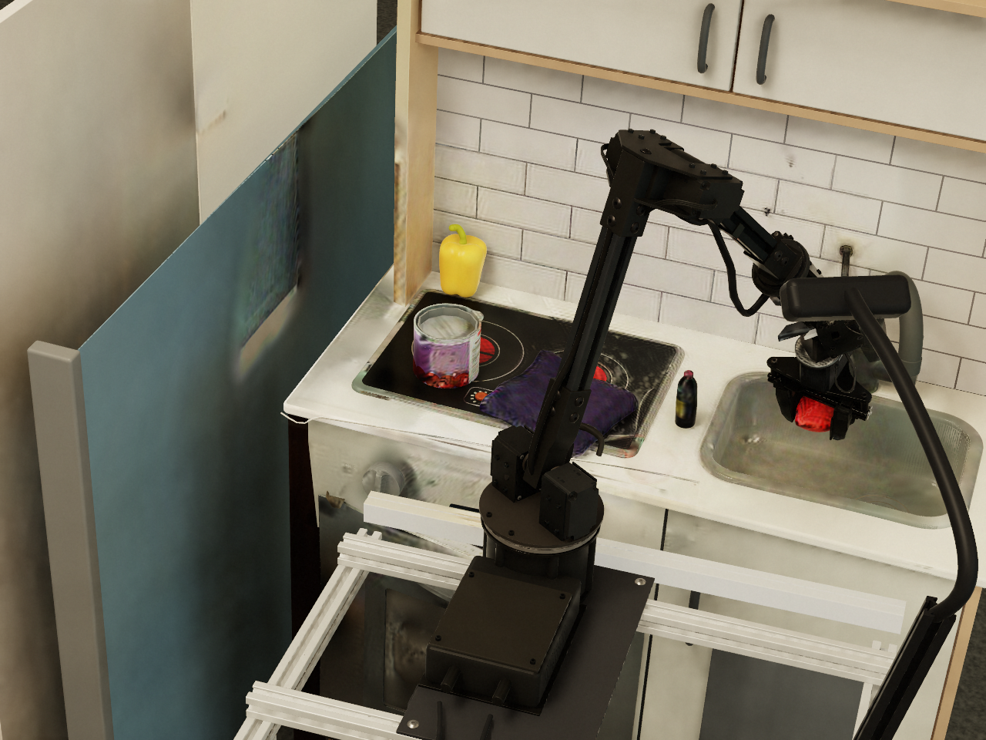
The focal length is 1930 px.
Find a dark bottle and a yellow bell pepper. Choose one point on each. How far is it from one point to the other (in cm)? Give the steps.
Dark bottle: at (685, 387), depth ≈ 176.3 cm
Yellow bell pepper: at (457, 270), depth ≈ 193.0 cm
Difference across the image ≈ 24.0 cm
Depth difference = 193.0 - 176.3 = 16.7 cm
Total distance = √(difference across the image² + depth difference²) = √(24.0² + 16.7²) = 29.2 cm
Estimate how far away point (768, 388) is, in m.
1.86
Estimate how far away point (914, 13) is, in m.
1.62
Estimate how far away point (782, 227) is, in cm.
183.6
